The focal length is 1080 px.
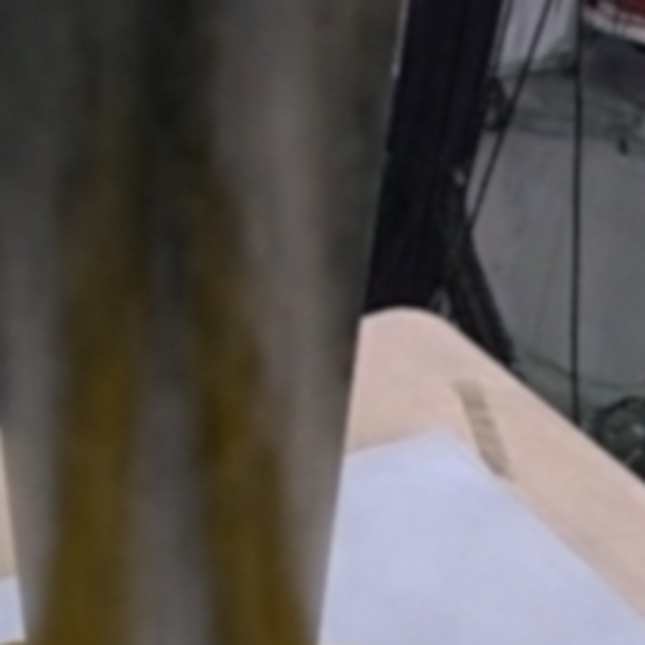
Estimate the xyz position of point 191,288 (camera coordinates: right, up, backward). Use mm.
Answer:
(-5, 1, -43)

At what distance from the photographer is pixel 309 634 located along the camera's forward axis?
0.207 ft

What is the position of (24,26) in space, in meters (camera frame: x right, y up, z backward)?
(-0.010, 0.010, -0.038)

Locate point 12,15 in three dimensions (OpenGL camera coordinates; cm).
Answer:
(-1.1, 1.1, -3.8)

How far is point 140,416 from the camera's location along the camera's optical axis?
0.047m

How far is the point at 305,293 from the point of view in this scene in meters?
0.046

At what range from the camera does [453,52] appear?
1.269 metres

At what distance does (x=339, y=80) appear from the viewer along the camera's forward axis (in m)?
0.041

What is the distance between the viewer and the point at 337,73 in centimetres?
4.1

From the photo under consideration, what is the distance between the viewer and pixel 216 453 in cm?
4.8

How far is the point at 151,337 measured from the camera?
1.74 inches

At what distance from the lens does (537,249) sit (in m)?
1.922
